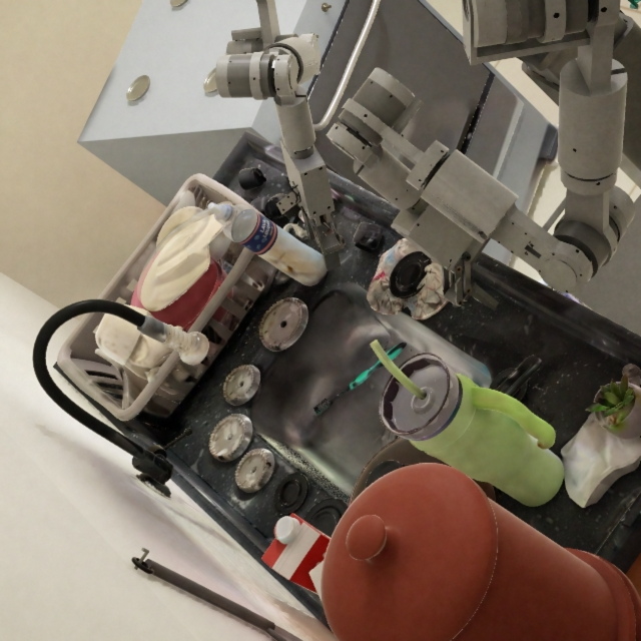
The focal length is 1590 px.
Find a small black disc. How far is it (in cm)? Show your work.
Pixel: (296, 487)
Opposite edges: (281, 514), (301, 473)
Apparent size = √((301 - 281)² + (514 - 473)²) = 46 px
Real size ≈ 6.8 cm
Distance from the camera = focal length × real size / apparent size = 1590 × 6.8 / 46 = 235.0 cm
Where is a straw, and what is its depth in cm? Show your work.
Pixel: (380, 352)
Opposite edges: (370, 342), (423, 399)
Apparent size = √((423 - 370)² + (399 - 342)²) = 78 px
Real size ≈ 9.7 cm
Distance from the camera = focal length × real size / apparent size = 1590 × 9.7 / 78 = 197.7 cm
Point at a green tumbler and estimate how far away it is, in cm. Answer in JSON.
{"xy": [520, 443], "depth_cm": 198.5}
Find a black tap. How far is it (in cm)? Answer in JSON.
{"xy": [166, 336], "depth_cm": 215.4}
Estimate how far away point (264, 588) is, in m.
2.093
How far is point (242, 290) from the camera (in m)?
2.616
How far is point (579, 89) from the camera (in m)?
1.735
